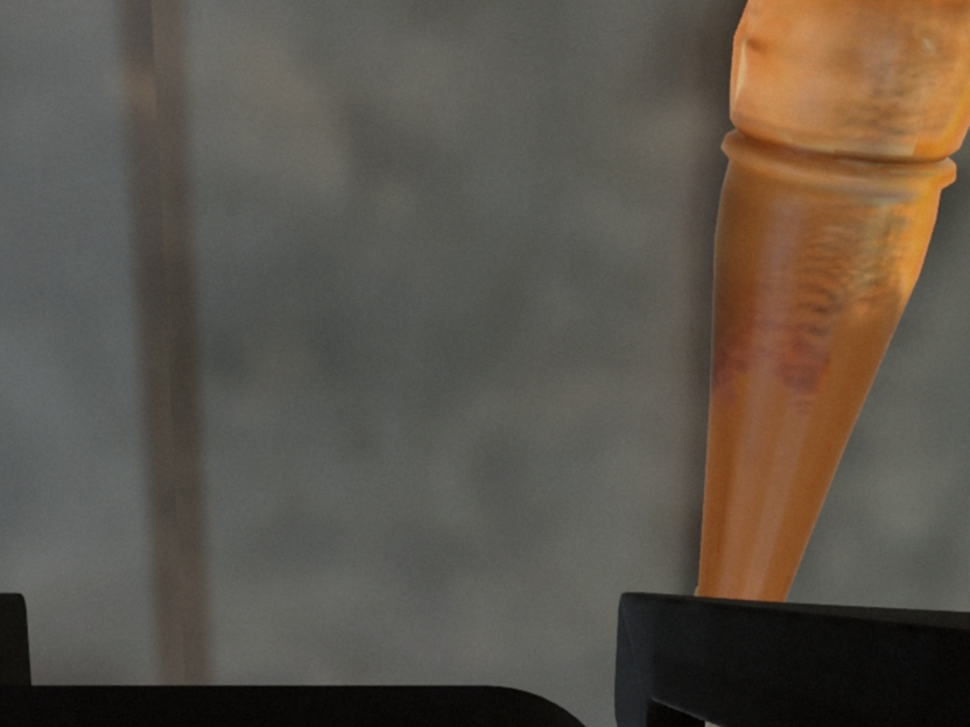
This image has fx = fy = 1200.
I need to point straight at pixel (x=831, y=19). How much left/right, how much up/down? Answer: 7.1 centimetres to the right, 7.1 centimetres up
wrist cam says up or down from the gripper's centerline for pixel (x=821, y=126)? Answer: up
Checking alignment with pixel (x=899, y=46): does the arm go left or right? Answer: right
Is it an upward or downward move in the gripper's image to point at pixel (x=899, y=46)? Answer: up
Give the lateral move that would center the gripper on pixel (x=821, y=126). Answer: 7.1 centimetres to the right
